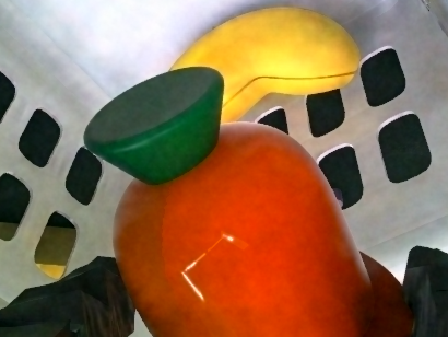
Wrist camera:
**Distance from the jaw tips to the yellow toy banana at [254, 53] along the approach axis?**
14.6 cm

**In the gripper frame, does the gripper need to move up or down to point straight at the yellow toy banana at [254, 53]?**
up

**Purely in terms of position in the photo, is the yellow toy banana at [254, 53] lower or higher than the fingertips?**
higher

